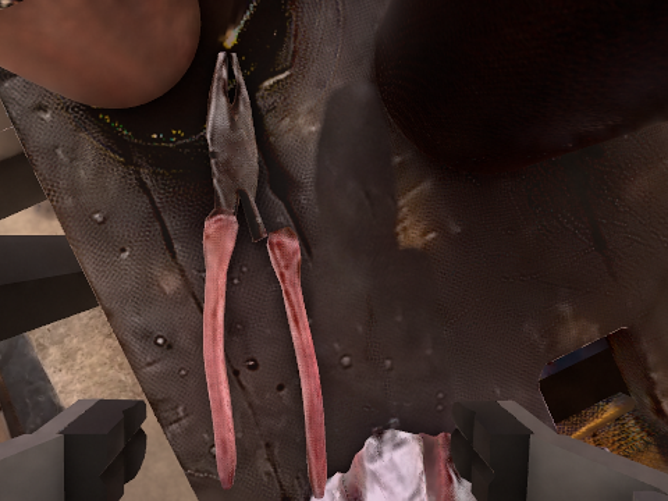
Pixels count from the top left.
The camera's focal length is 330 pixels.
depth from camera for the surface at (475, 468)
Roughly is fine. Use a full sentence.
The distance between the lens and the surface at (475, 468) is 8 centimeters.
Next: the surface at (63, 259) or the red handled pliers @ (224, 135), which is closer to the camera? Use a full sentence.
From the camera's viewpoint, the closer of the surface at (63, 259) and the red handled pliers @ (224, 135) is the red handled pliers @ (224, 135).
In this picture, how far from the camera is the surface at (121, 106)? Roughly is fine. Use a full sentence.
The surface at (121, 106) is at a depth of 17 centimeters.
